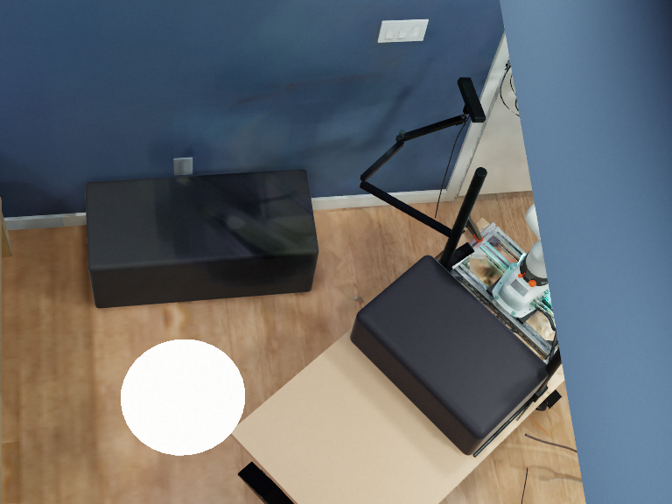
Taking 2 metres as the threshold, is pixel (420, 193) beyond it from the camera? (Y/N) Y
Can you tell how far the black box at (159, 218) is from the camera? Roughly 4.28 metres
What distance separates pixel (503, 199) from the black box at (159, 218)? Roughly 1.56 metres
Find the depth of pixel (503, 199). Roughly 4.90 metres
Who's farther from the camera here, pixel (226, 270) or pixel (90, 45)? Pixel (226, 270)
